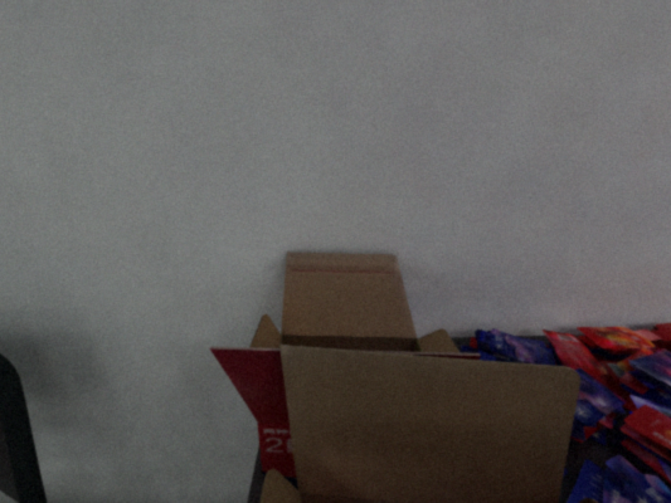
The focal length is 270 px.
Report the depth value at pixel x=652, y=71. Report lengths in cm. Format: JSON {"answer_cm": 43.5}
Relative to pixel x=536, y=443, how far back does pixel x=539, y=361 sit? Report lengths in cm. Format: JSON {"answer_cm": 28.1}
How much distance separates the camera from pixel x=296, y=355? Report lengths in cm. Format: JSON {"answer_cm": 22.2}
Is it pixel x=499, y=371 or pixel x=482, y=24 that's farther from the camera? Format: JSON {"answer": "pixel x=482, y=24"}
